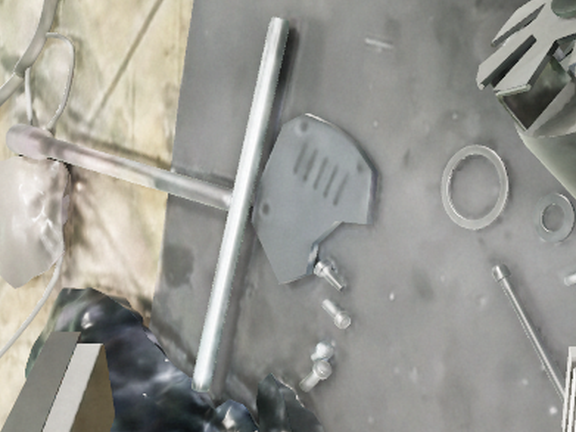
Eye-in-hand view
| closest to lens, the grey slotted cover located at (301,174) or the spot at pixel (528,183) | The spot at pixel (528,183). |
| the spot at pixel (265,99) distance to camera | 574 millimeters. |
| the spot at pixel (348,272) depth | 544 millimeters. |
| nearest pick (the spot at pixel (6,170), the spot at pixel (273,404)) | The spot at pixel (273,404). |
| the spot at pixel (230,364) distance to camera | 603 millimeters. |
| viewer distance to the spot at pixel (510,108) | 328 millimeters. |
